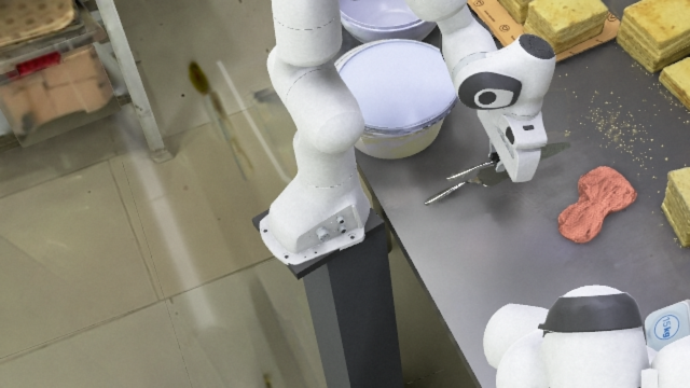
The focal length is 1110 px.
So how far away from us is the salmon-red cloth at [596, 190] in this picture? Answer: 2.17 meters
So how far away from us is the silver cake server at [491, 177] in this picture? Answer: 2.24 meters
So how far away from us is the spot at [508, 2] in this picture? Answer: 2.52 meters
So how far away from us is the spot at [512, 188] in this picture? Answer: 2.22 meters
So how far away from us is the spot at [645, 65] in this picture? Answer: 2.39 meters
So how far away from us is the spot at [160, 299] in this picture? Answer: 3.16 meters
